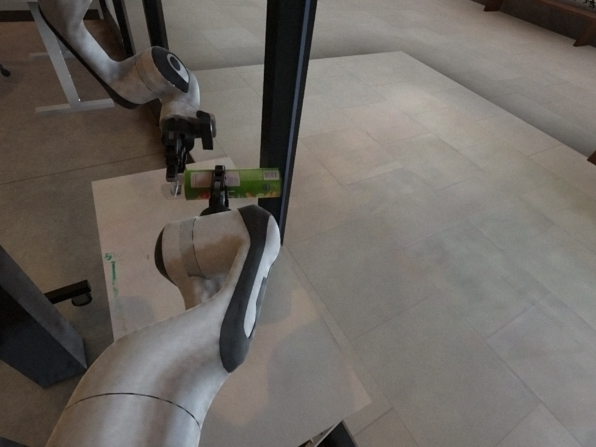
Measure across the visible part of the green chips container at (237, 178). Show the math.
Real size ≈ 6.6 cm
Edge pixels: (253, 168), (254, 197)
Size in pixels = √((254 - 253)² + (197 - 168)²) = 29 px
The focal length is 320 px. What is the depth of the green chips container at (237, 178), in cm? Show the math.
Distance = focal length × real size / size in pixels = 320 × 6.6 / 29 = 72.8 cm
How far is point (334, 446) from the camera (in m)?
1.064
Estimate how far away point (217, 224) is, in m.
0.449
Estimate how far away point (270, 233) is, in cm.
45.2
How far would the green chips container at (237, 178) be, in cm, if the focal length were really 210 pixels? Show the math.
Distance = focal length × real size / size in pixels = 210 × 6.6 / 29 = 47.8 cm
